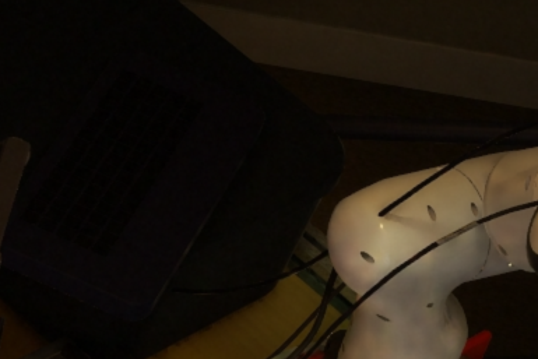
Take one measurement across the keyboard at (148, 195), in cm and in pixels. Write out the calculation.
Physical size ≈ 17.6 cm
Edges: (55, 139), (202, 228)
Apparent size = sqrt((202 - 55)^2 + (228 - 139)^2) = 172 px
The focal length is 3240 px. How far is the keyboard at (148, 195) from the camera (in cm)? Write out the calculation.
Depth = focal length * physical size / apparent size = 3240 * 17.6 / 172 = 331.5 cm
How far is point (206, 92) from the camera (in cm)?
334.3
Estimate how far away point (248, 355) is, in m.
3.391
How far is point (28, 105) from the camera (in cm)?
329.1
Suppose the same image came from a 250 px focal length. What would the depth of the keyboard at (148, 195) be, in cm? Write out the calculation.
Depth = focal length * physical size / apparent size = 250 * 17.6 / 172 = 25.6 cm
